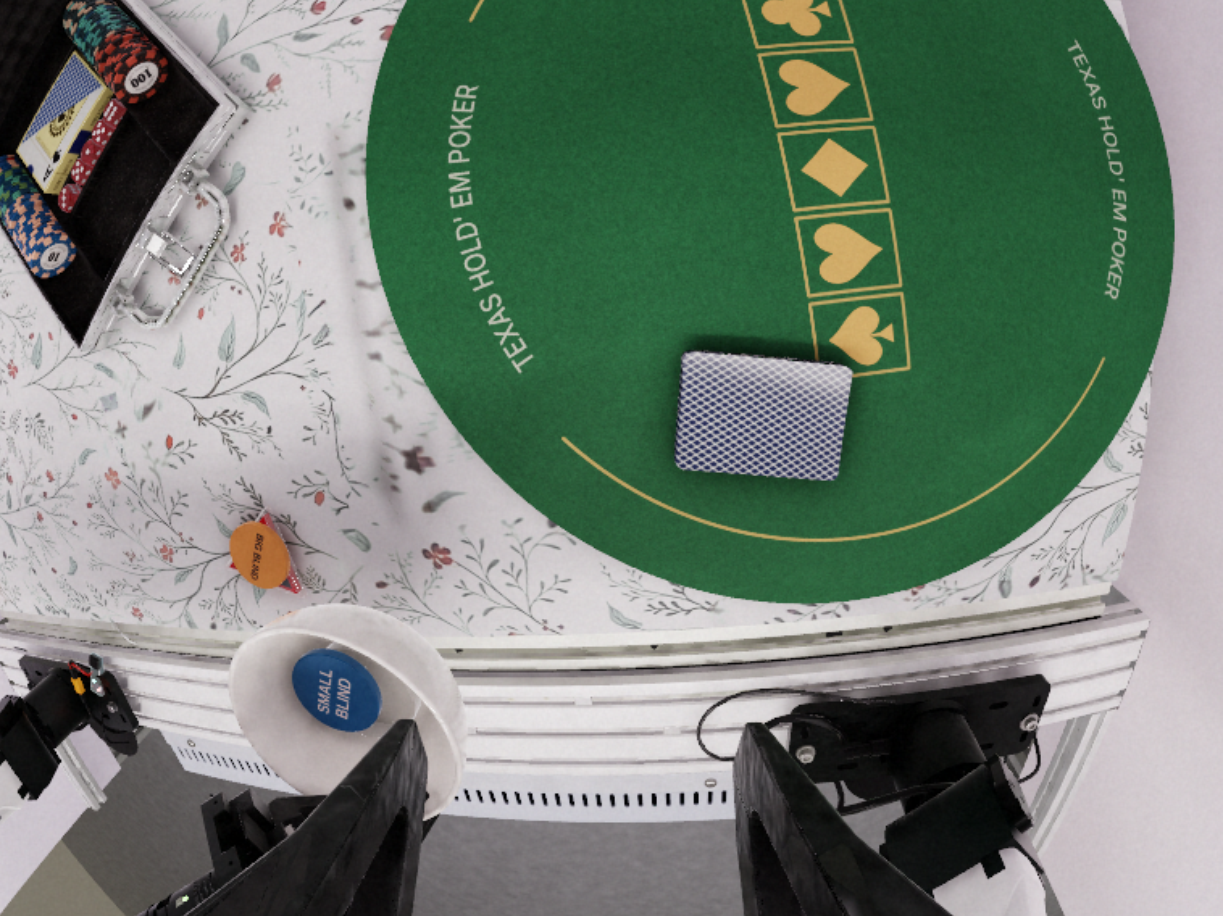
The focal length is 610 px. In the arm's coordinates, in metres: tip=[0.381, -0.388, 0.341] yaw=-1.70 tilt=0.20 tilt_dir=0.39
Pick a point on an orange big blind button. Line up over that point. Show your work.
Orange big blind button: at (255, 544)
Where the gripper would land: (633, 416)
Gap right in the picture ≈ -0.246 m
Gap up in the picture ≈ -0.087 m
Picture right, in the arm's axes = (cos(yaw), sin(yaw)) = (cos(-1.70), sin(-1.70)) = (-0.129, -0.992)
Picture up, in the arm's axes = (-sin(yaw), cos(yaw)) = (0.992, -0.129)
Move = gap right * picture right + gap up * picture up = -0.246 * (-0.129, -0.992) + (-0.087) * (0.992, -0.129) = (-0.055, 0.255) m
Goal = tip + move = (0.381, -0.388) + (-0.055, 0.255) = (0.326, -0.133) m
Length of the move = sqrt((-0.055)^2 + 0.255^2) = 0.261 m
Lined up already (within 0.02 m)? 0.261 >= 0.02, so no
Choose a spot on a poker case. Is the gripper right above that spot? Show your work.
Poker case: at (118, 191)
Where the gripper would land: (633, 416)
Gap right in the picture ≈ -0.346 m
Gap up in the picture ≈ 0.162 m
Picture right, in the arm's axes = (cos(yaw), sin(yaw)) = (cos(-1.70), sin(-1.70)) = (-0.129, -0.992)
Picture up, in the arm's axes = (-sin(yaw), cos(yaw)) = (0.992, -0.129)
Move = gap right * picture right + gap up * picture up = -0.346 * (-0.129, -0.992) + 0.162 * (0.992, -0.129) = (0.205, 0.322) m
Goal = tip + move = (0.381, -0.388) + (0.205, 0.322) = (0.586, -0.066) m
Length of the move = sqrt(0.205^2 + 0.322^2) = 0.382 m
Lined up (within 0.02 m)? 0.382 >= 0.02, so no
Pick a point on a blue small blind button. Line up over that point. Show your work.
Blue small blind button: at (320, 678)
Where the gripper would land: (633, 416)
Gap right in the picture ≈ -0.144 m
Gap up in the picture ≈ -0.105 m
Picture right, in the arm's axes = (cos(yaw), sin(yaw)) = (cos(-1.70), sin(-1.70)) = (-0.129, -0.992)
Picture up, in the arm's axes = (-sin(yaw), cos(yaw)) = (0.992, -0.129)
Move = gap right * picture right + gap up * picture up = -0.144 * (-0.129, -0.992) + (-0.105) * (0.992, -0.129) = (-0.086, 0.156) m
Goal = tip + move = (0.381, -0.388) + (-0.086, 0.156) = (0.295, -0.232) m
Length of the move = sqrt((-0.086)^2 + 0.156^2) = 0.178 m
Lined up already (within 0.02 m)? 0.178 >= 0.02, so no
